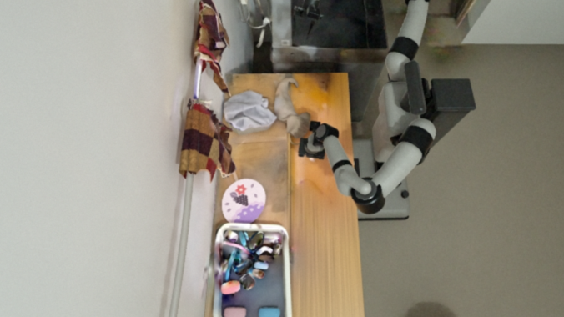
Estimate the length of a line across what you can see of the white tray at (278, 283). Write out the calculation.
Actual span ≈ 26.2 cm
Opposite edges: (214, 271), (289, 271)
Span in pixels = 289 - 214 = 75 px
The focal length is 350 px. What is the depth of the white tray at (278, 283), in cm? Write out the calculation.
Distance = focal length · actual span / span in pixels = 350 · 26.2 / 75 = 122.3 cm
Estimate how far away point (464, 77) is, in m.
2.596
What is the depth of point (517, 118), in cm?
248.0
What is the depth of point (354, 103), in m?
2.113
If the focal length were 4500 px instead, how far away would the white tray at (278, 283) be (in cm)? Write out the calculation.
Distance = focal length · actual span / span in pixels = 4500 · 26.2 / 75 = 1572.0 cm
